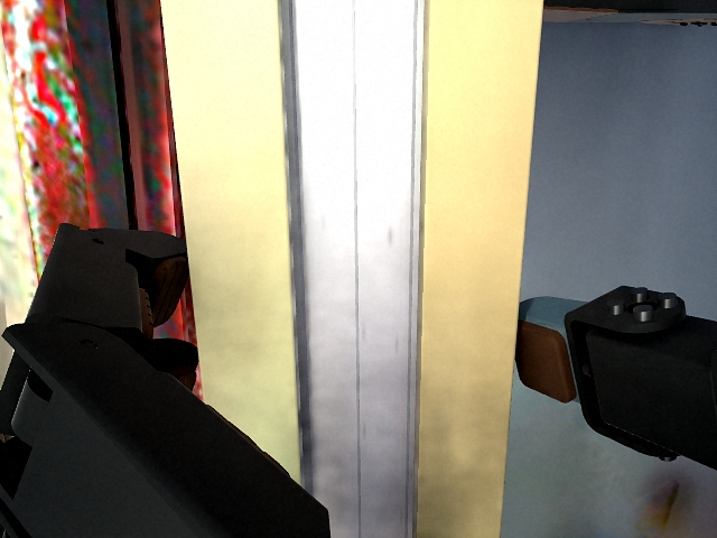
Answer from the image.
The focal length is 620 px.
depth of the long dark strip at pixel (103,189)
A rough figure will do.
17 cm.
From the camera's point of view, how much farther is point (329,94) than point (119,364)? A rough figure will do.
5 cm.
How far away does point (443,516) sit from the point where this was shot? A rough figure will do.
17 cm.
distance camera point (390,90)
A rough figure will do.
14 cm.
Point (27,272) or point (280,241): which one is nearer the camera?
Point (280,241).
Taking depth into account, what's the distance between the long dark strip at pixel (103,189) and point (119,364)? A rough figure will do.
10 cm.
From this vantage point, how far off is point (231,80)? A rough figure will do.
13 cm.
What's the as-the-crow-flies distance from point (27,272) to point (390,90)? A rough figure will do.
13 cm.
